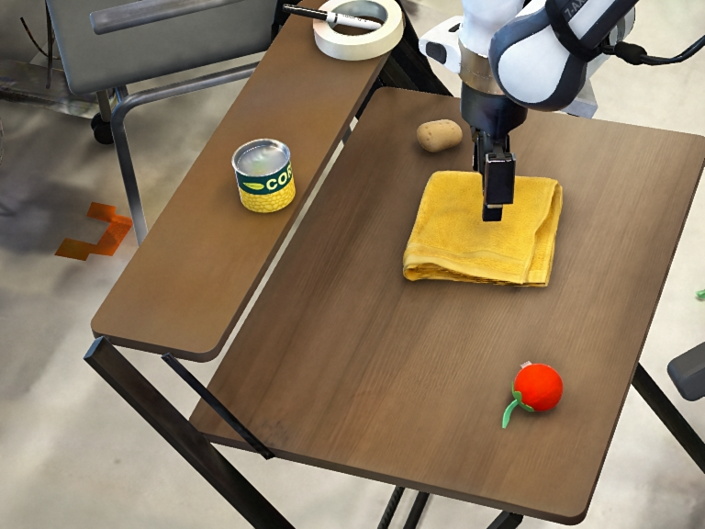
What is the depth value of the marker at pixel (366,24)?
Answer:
Estimated at 2.12 m.
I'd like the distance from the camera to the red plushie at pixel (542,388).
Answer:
Around 1.79 m.
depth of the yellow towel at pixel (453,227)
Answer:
Approximately 2.02 m.
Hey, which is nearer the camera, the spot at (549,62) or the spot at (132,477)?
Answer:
It looks like the spot at (549,62) is nearer.
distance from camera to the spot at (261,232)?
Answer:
I'd estimate 1.88 m.
